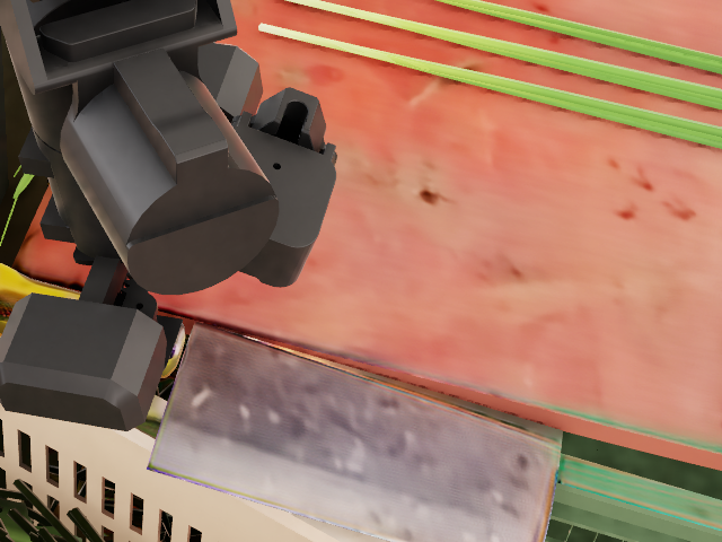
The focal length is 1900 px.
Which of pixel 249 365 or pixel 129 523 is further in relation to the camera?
pixel 129 523

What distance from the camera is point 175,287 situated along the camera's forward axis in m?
0.662

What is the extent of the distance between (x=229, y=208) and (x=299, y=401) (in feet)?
0.745

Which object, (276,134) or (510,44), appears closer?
(276,134)

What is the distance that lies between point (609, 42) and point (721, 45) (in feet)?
0.207

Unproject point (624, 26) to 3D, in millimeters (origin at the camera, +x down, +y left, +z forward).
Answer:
(-132, -142, 1026)

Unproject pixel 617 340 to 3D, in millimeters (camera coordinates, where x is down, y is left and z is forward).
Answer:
(33, -121, 899)

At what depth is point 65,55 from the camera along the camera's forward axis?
64.4cm

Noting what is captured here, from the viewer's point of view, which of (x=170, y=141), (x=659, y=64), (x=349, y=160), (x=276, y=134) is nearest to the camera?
(x=170, y=141)

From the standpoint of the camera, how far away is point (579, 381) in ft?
2.893

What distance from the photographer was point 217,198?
64.1 centimetres

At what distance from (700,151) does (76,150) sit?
1.378 ft

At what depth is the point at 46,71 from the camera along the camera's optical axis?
64.2 centimetres

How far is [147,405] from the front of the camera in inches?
29.04

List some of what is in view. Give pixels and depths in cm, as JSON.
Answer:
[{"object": "green onion stalk", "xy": [636, 119], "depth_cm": 98.1}, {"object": "cleaver knife", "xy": [317, 407], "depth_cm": 86.0}]

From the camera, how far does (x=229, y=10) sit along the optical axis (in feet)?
2.180

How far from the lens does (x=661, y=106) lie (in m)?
0.994

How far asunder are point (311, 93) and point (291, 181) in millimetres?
227
